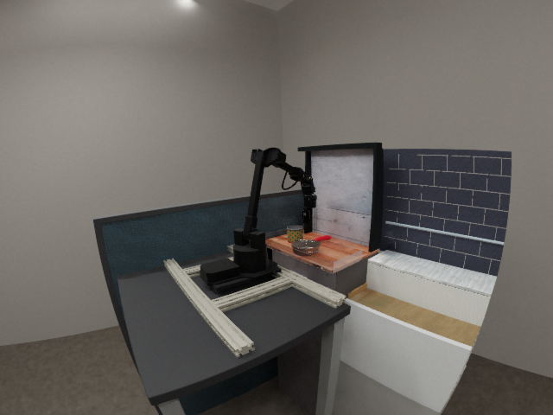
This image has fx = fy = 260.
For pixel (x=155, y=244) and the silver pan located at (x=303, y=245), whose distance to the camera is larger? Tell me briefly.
The silver pan located at (x=303, y=245).
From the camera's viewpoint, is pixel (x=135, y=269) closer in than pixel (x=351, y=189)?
Yep
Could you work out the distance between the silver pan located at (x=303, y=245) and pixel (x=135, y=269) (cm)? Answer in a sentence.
I'd say 63.7 centimetres.
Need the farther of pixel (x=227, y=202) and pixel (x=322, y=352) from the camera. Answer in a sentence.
That would be pixel (x=227, y=202).
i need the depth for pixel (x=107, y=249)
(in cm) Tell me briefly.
About 72.7 centimetres.
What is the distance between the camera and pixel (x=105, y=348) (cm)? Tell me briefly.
141.2 centimetres or so.
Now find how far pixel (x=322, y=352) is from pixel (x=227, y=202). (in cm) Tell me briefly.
Around 63.9 centimetres.
